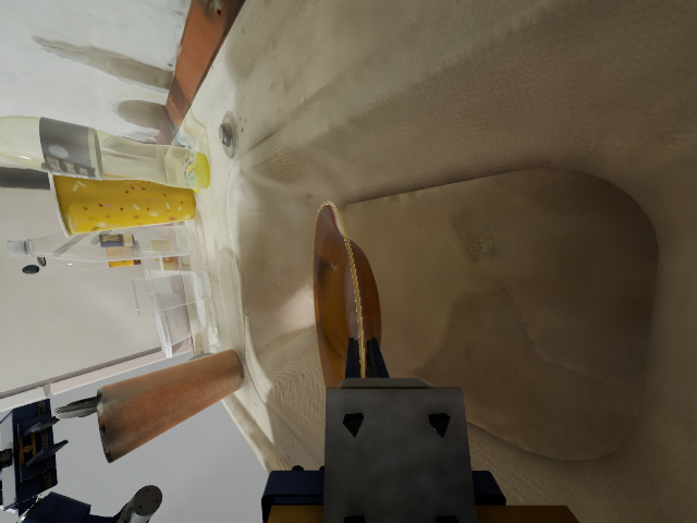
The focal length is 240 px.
Operator: Is the clear plastic bottle located at (101, 148) less than 10 cm from the camera? Yes or no?
Robot: no
Operator: How far is the metal sink stopper located at (228, 141) away from point (266, 296)? [cm]
Robot: 22.0
Operator: how far away is the metal sink stopper located at (228, 141) from the camera in this shot
[cm]
Robot: 29.1
Operator: Tell me which of point (133, 418) and point (41, 426) is more distant from the lens.
Robot: point (41, 426)
